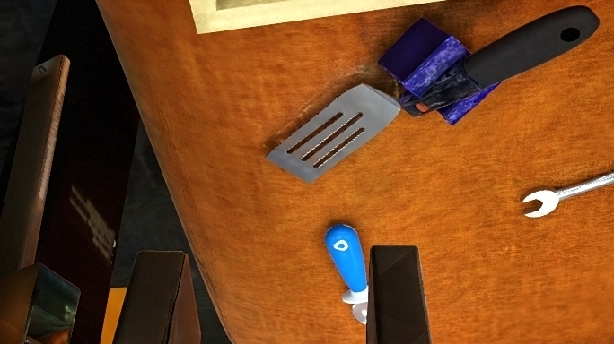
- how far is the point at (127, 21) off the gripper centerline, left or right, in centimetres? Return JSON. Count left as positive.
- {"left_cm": 11.5}
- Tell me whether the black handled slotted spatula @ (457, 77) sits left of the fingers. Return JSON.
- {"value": false}
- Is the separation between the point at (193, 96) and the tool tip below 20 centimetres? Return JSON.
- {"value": false}
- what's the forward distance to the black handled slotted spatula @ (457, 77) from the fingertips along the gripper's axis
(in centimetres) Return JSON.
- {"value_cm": 28.9}
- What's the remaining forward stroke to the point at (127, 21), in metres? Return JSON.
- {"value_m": 0.362}
